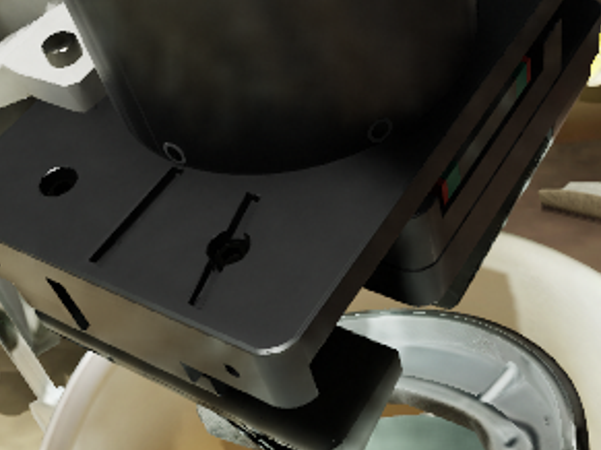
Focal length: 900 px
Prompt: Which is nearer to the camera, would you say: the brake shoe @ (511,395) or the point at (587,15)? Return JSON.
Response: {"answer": "point at (587,15)"}

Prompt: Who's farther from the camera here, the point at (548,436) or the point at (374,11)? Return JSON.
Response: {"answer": "point at (548,436)"}

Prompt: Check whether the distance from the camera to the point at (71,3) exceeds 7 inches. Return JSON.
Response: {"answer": false}

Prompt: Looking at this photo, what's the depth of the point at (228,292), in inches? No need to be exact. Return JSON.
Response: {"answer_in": 4}

